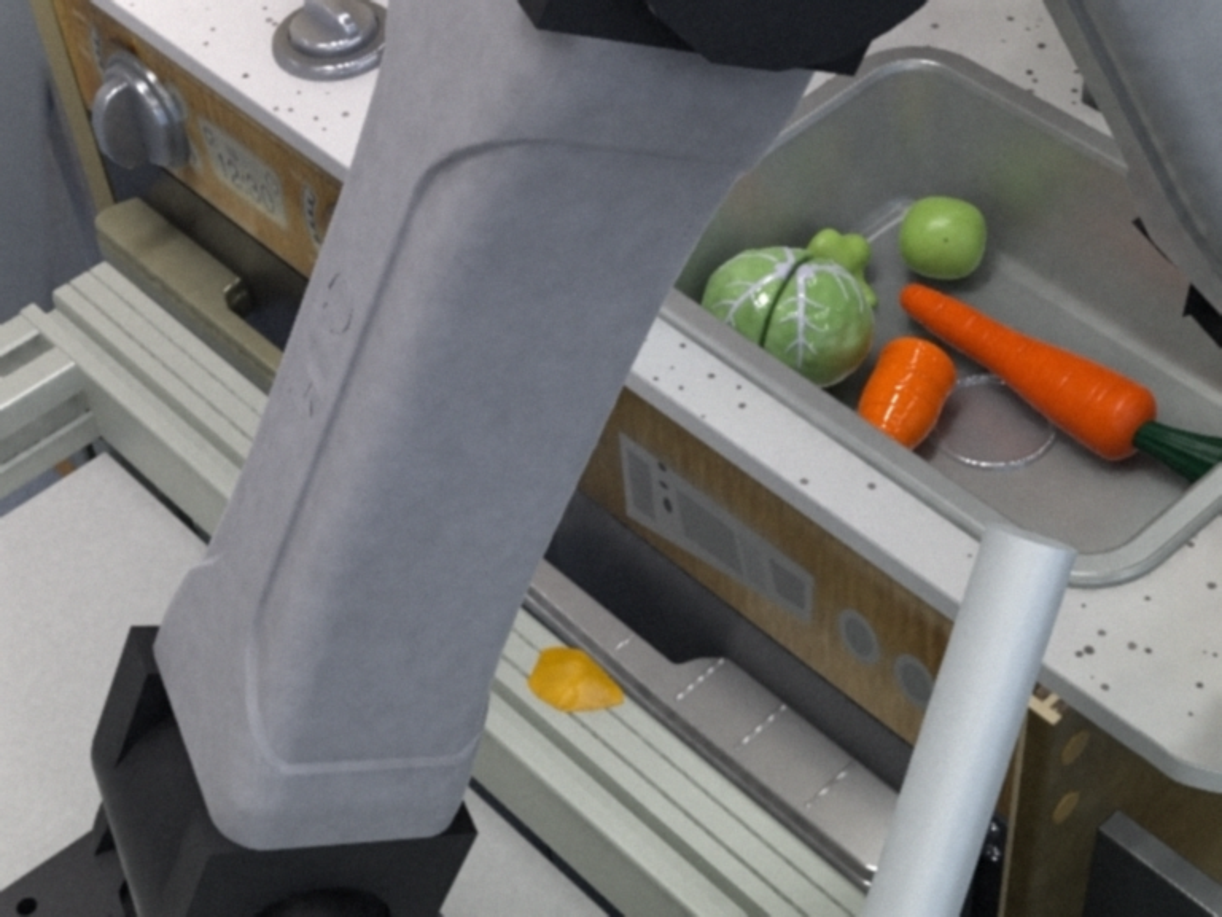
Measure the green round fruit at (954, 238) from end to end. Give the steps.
Actual span ~ 3.5 cm
Edges: (899, 238), (986, 238)
Span in the image = 986 - 899 = 87 px
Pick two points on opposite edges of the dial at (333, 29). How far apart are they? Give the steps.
Actual span ~ 3.7 cm
Edges: (289, 29), (377, 29)
Span in the image = 377 - 289 = 88 px
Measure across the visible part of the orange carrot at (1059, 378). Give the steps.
Actual span ~ 2.6 cm
Edges: (1040, 412), (1074, 353)
Span in the image = sqrt((1074 - 1040)**2 + (412 - 353)**2) = 68 px
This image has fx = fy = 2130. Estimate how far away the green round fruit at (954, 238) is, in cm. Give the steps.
Distance from the camera = focal length * actual span / span in the image = 2130 * 3.5 / 87 = 85.7 cm
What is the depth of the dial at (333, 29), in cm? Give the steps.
Distance from the camera = focal length * actual span / span in the image = 2130 * 3.7 / 88 = 89.6 cm
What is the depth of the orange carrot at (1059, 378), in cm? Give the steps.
Distance from the camera = focal length * actual span / span in the image = 2130 * 2.6 / 68 = 81.4 cm
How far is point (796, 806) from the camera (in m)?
0.79
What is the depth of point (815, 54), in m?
0.34
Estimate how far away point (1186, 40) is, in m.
0.40
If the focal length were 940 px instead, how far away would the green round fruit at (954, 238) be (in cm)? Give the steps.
Distance from the camera = focal length * actual span / span in the image = 940 * 3.5 / 87 = 37.8 cm
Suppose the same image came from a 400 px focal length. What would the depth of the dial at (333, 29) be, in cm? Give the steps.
Distance from the camera = focal length * actual span / span in the image = 400 * 3.7 / 88 = 16.8 cm
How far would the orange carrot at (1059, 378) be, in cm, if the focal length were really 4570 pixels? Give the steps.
Distance from the camera = focal length * actual span / span in the image = 4570 * 2.6 / 68 = 174.7 cm
